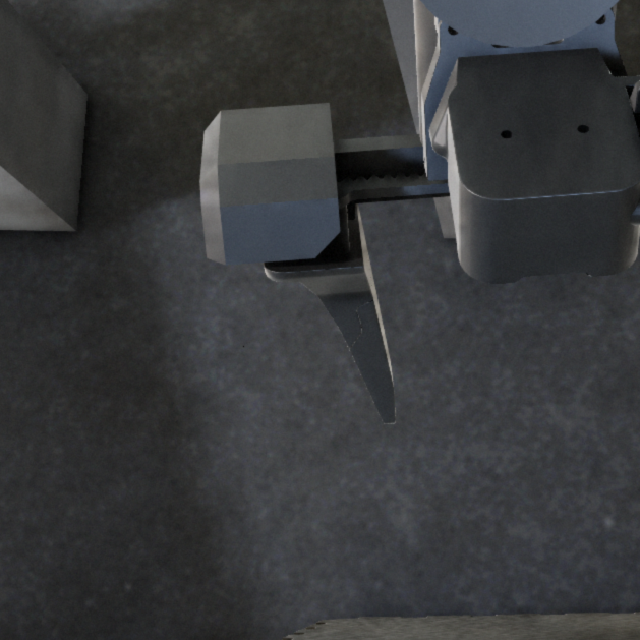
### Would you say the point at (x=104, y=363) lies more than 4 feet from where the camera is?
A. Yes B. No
A

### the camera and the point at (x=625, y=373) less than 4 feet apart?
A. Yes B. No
B

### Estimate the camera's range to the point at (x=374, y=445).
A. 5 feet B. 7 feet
A

